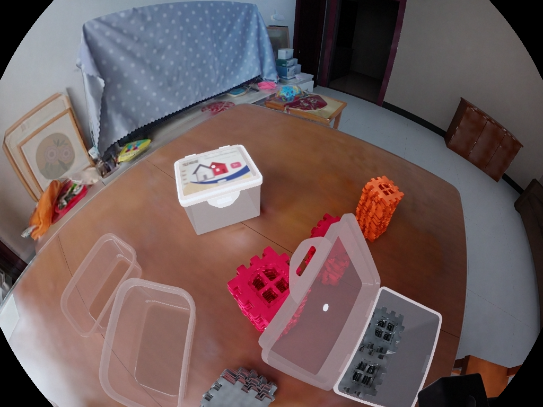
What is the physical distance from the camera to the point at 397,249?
31.5cm

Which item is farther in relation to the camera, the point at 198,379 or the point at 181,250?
the point at 181,250

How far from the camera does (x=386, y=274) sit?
0.28 metres

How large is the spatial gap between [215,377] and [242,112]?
69.0cm

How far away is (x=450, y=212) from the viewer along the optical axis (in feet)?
1.24

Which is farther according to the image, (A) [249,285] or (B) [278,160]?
(B) [278,160]

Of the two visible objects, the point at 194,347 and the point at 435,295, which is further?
the point at 435,295

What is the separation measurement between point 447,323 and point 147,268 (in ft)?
1.67

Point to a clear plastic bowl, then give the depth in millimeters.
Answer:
[172, 330], 217 millimeters

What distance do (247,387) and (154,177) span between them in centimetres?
43.5

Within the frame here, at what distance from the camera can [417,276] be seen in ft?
0.91

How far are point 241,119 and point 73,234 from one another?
556mm

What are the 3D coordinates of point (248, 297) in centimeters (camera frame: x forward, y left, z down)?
(14.2, 1.7, 7.0)

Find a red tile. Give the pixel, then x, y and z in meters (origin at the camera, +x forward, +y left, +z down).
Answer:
(247, 293), at (0.145, 0.018, 0.068)

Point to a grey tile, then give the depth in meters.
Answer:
[364,387], 0.134 meters

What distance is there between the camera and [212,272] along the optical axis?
28.2cm

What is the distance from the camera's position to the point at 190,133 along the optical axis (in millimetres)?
539

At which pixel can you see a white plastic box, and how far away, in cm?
[215, 197], 27.1 cm

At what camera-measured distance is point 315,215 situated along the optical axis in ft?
1.18

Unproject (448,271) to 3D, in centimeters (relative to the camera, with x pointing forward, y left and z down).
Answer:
(27.8, -34.2, 13.2)

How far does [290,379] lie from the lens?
18.7 centimetres
